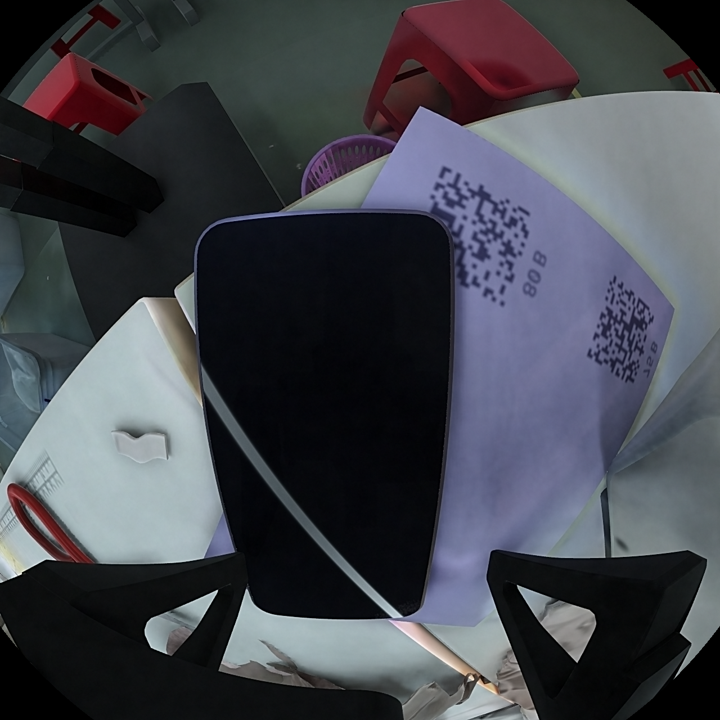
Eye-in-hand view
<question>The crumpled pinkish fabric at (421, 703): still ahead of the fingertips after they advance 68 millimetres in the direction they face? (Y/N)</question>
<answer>N</answer>
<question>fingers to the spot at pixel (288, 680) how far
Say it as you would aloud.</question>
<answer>One hundred sixty-nine millimetres</answer>
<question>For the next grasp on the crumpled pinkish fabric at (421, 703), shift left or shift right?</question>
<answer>Right</answer>
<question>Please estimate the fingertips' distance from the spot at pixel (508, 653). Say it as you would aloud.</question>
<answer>One hundred eighty-two millimetres</answer>
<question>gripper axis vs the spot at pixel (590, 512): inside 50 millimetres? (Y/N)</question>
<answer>N</answer>
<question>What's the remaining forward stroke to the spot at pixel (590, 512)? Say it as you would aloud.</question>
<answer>Twenty-two millimetres</answer>
